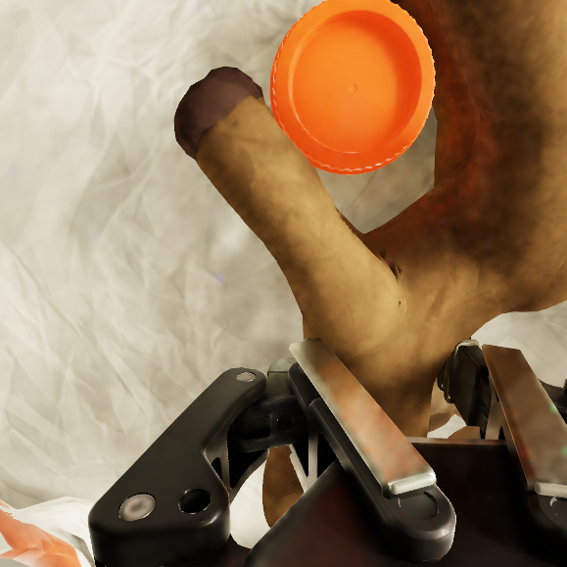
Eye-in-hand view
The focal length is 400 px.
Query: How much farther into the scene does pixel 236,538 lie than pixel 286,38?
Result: About 11.7 cm further away.
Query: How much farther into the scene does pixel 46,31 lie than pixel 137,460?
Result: About 8.8 cm further away.
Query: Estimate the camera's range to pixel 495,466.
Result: Roughly 8.2 cm from the viewpoint.
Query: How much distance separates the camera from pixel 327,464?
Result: Estimated at 9.7 cm.
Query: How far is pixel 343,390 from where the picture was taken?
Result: 9.3 cm from the camera.
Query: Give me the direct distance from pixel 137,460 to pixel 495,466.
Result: I get 7.4 cm.
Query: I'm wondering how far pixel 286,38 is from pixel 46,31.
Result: Close to 11.9 cm.
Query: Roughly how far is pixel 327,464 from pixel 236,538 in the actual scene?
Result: Best guess: 17.7 cm.
